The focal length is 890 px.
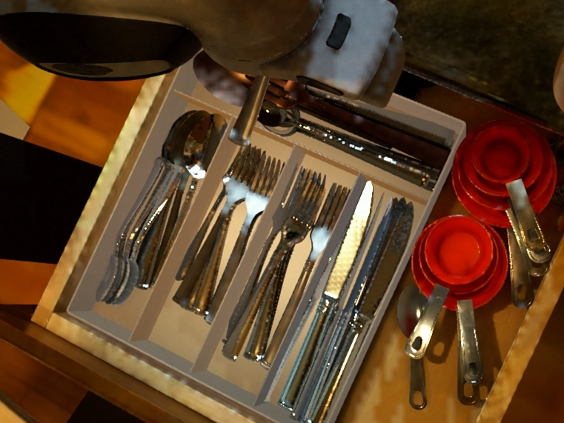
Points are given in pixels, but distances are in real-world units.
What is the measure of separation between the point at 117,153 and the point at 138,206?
61 millimetres

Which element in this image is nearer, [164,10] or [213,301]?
[164,10]

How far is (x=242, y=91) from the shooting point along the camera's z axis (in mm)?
897

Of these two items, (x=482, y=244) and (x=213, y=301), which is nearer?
(x=482, y=244)

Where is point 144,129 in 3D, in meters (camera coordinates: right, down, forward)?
(-0.136, -0.081, 0.888)

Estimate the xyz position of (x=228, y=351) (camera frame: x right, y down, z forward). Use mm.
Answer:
(-53, 138, 884)

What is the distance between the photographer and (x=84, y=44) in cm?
45.6

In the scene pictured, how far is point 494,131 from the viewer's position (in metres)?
0.818

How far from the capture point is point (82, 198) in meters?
1.208

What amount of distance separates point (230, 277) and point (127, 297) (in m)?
0.110

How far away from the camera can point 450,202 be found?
86.3 cm

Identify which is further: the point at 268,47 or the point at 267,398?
the point at 267,398

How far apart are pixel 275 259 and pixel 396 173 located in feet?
0.476

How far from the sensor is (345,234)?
85.6 centimetres

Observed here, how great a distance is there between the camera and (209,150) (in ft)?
2.996

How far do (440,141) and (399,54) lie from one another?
27.7 cm

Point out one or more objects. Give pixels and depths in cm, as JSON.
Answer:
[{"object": "serving utensils", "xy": [390, 135], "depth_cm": 86.1}, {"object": "table knife", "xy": [348, 307], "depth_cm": 85.7}, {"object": "serving utensil", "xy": [425, 169], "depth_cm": 86.4}, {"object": "dinner fork", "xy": [248, 289], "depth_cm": 88.6}]

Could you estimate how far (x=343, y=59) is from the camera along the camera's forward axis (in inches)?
21.59
